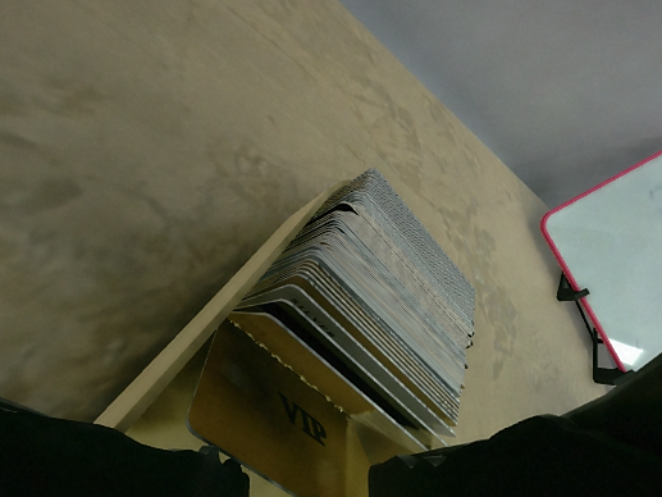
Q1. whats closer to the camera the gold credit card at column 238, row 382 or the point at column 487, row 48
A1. The gold credit card at column 238, row 382

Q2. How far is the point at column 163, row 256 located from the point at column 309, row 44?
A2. 0.200 m

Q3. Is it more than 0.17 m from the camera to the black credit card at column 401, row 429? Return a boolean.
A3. False

